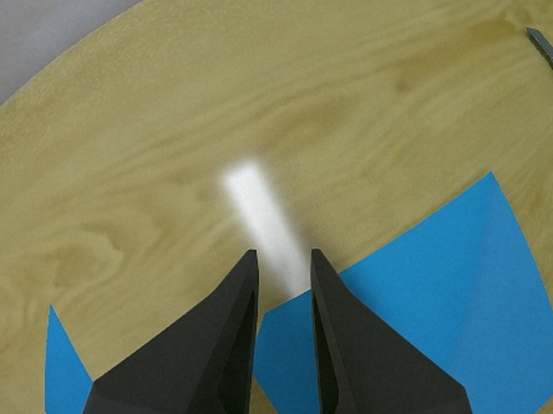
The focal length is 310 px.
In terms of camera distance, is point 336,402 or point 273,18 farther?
point 273,18

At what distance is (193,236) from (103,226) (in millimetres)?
68

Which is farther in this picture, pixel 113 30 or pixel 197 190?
pixel 113 30

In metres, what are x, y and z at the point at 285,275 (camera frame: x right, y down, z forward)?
(0.005, 0.041, 0.182)

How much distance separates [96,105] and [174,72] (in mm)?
69

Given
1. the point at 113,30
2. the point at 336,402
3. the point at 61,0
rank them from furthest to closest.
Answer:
the point at 113,30 > the point at 61,0 > the point at 336,402

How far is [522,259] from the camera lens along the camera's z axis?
0.17 meters

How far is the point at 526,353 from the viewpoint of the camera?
161 mm

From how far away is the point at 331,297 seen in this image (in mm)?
74

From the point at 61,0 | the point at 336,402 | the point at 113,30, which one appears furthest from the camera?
the point at 113,30

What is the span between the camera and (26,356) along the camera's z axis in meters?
0.18

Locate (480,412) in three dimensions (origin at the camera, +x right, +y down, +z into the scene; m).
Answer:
(0.146, 0.156, 0.159)

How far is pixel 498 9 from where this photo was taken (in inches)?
7.73

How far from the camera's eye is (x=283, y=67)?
0.20 m

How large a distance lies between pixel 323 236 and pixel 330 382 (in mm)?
105

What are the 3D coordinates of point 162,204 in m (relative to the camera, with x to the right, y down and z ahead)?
(-0.073, -0.001, 0.191)

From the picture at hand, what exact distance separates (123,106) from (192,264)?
0.12 metres

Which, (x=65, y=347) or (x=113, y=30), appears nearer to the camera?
(x=65, y=347)

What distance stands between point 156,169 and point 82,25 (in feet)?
0.53

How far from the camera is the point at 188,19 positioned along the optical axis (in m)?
0.21

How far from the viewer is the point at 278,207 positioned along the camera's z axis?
7.35 inches

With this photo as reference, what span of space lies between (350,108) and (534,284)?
189 millimetres

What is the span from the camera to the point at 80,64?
210 mm
